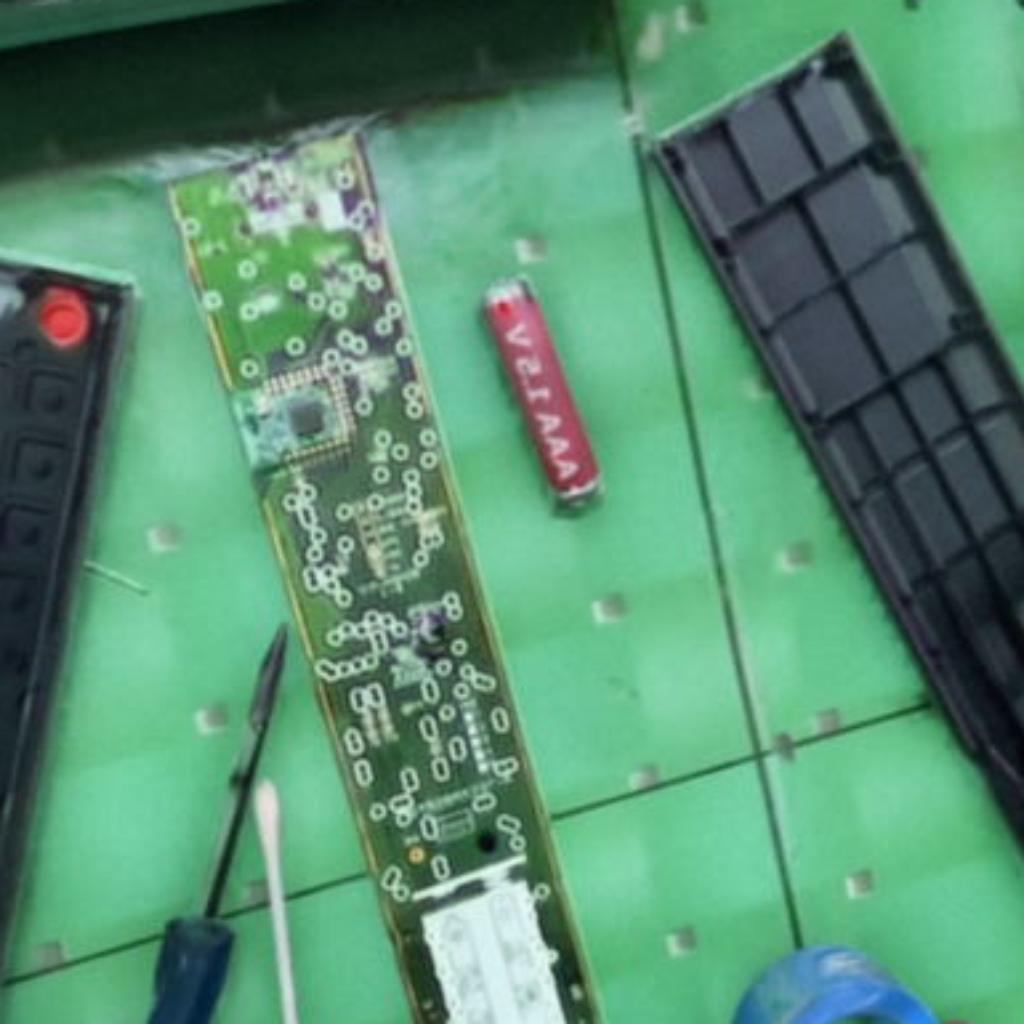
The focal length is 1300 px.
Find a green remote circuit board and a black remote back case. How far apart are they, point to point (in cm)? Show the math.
Green remote circuit board: at (307, 341), depth ≈ 23.9 cm
Black remote back case: at (929, 352), depth ≈ 25.9 cm
Difference across the image ≈ 12.2 cm
Depth difference = 25.9 − 23.9 = 2.0 cm
Total distance = √(difference across the image² + depth difference²) = √(12.2² + 2.0²) = 12.4 cm
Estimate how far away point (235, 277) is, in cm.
23.5
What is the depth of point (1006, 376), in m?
0.259
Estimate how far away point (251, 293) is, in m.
0.236
